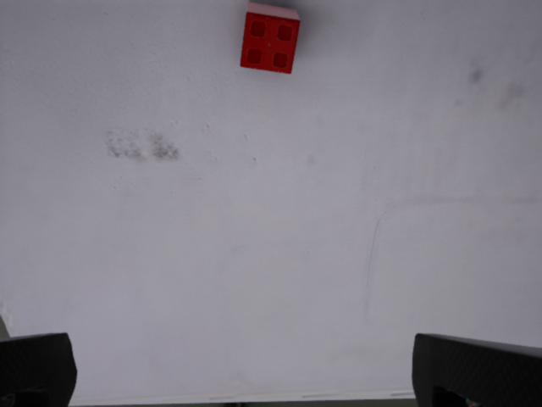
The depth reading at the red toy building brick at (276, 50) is 27.8 cm.
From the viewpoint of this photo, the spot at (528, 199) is 38.3 cm away.
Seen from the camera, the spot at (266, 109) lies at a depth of 33.9 cm.
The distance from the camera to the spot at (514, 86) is 33.5 cm.
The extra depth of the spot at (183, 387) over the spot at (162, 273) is 7.5 cm.
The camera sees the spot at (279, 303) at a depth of 43.2 cm.
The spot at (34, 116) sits 33.7 cm from the camera.
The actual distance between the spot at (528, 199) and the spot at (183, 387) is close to 36.5 cm.
